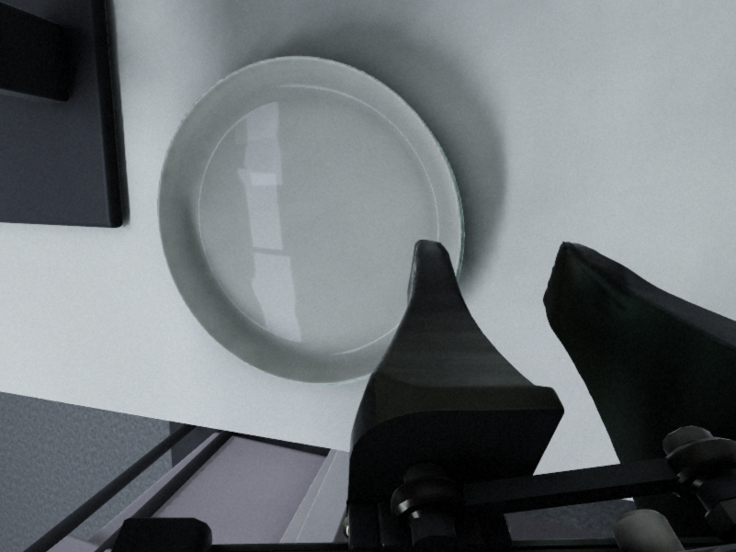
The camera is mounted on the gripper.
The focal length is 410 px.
### depth from camera for the grey plate located at 319,163
I need it in millimeters. Digits only.
233

### I want to know how far the monitor stand located at 39,78 is from the camera. I need it in millimeters. Digits only.
263

### Which is the closer of the two, the point at 192,130 or the point at 239,403?
point at 192,130

### camera to the point at 594,253 longer than camera to the point at 630,259?
no

### The grey plate located at 319,163 to the monitor stand located at 39,78, how far? I need it in millimeters. Digits only.
202

### Who's closer to the camera, the point at 597,98 or the point at 240,469?
point at 597,98

### distance camera the point at 252,272
I need it in millimeters. Digits only.
264

